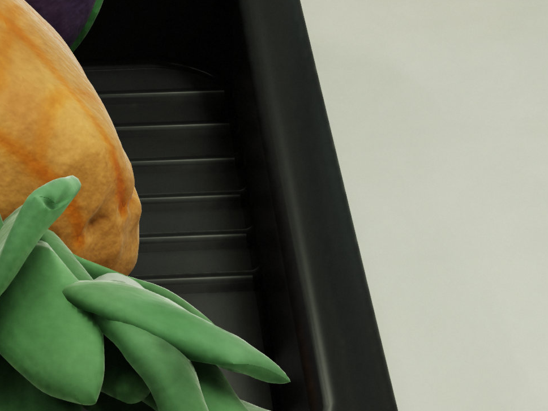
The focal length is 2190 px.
distance from camera to the spot at 357,78: 0.542 metres
distance between the spot at 53,142 and the spot at 69,269: 0.025 metres
depth of the spot at 69,269: 0.342 metres
the spot at 419,262 depth value: 0.465 metres
the spot at 264,262 distance from lens: 0.449 metres
the spot at 104,298 distance to camera: 0.329 metres
true distance the spot at 264,262 to the spot at 419,262: 0.037 metres
farther target (the spot at 53,142, the spot at 263,51): the spot at 263,51
